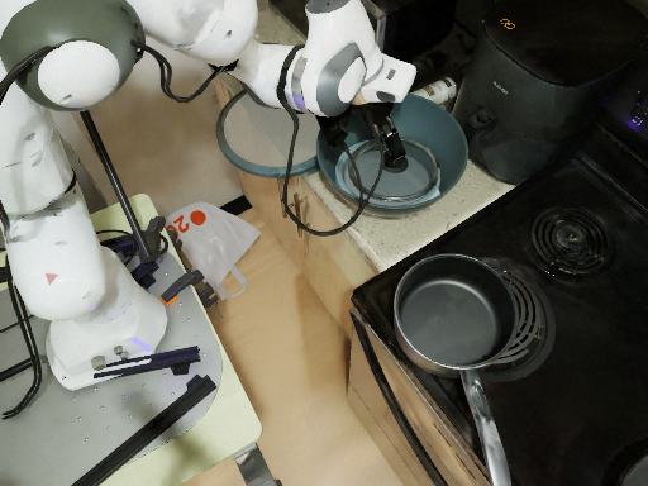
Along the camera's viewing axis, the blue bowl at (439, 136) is 43.6 in out.
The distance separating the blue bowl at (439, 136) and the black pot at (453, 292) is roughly 14.2 in.
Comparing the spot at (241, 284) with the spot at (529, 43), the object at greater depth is the spot at (241, 284).
